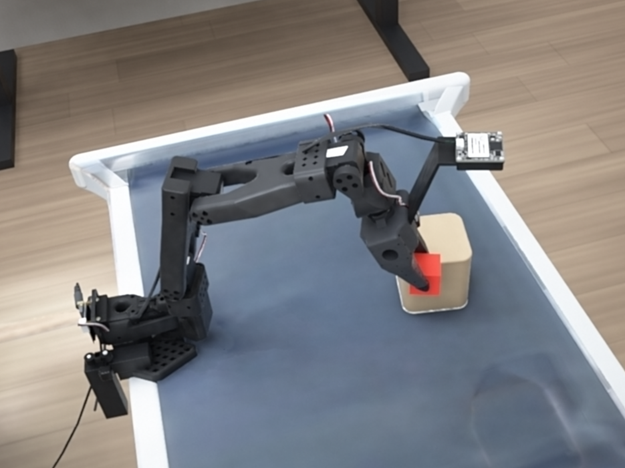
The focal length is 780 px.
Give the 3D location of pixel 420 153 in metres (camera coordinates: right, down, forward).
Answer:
(0.149, -0.111, 1.083)

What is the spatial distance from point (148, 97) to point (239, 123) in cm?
151.6

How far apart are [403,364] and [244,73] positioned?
1.914 metres

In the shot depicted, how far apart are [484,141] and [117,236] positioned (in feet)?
1.763

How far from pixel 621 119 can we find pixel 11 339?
5.757 feet

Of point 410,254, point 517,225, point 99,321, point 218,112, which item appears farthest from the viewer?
point 218,112

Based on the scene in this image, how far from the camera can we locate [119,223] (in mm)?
1030

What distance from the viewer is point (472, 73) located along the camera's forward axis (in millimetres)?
2493

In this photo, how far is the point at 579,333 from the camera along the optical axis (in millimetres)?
845

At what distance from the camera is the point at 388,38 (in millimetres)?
2615

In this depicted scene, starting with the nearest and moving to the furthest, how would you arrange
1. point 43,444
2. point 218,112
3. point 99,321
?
point 99,321 → point 43,444 → point 218,112

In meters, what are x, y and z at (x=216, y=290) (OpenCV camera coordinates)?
(-0.114, 0.067, 0.931)

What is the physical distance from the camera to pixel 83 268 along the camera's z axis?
6.571 feet

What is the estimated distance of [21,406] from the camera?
171.3cm

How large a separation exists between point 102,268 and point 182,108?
0.692 meters

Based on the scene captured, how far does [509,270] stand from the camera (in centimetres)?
91.7

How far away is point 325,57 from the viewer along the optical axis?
2.628 m

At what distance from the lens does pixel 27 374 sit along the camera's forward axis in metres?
1.776

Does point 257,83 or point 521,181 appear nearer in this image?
point 521,181

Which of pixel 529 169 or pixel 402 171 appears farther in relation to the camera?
pixel 529 169

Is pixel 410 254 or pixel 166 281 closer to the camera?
pixel 410 254

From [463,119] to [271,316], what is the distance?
157.2 centimetres

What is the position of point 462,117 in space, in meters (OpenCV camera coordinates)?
(0.445, -0.348, 2.333)
